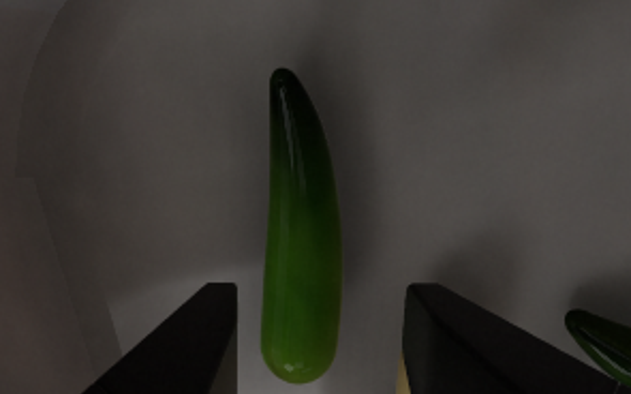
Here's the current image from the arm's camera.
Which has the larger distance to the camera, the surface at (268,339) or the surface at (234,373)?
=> Checking the surface at (268,339) against the surface at (234,373), the farther from the camera turns out to be the surface at (268,339).
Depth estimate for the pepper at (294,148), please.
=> From where the picture was taken, the pepper at (294,148) is about 11.6 cm away.
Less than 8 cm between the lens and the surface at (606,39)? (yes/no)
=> no
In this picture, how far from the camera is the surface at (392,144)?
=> The surface at (392,144) lies at roughly 13.0 cm from the camera.
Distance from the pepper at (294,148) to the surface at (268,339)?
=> Measured point to point, the surface at (268,339) and the pepper at (294,148) are 3.1 cm apart.
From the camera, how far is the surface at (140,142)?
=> The image puts the surface at (140,142) at a depth of 12.5 cm.
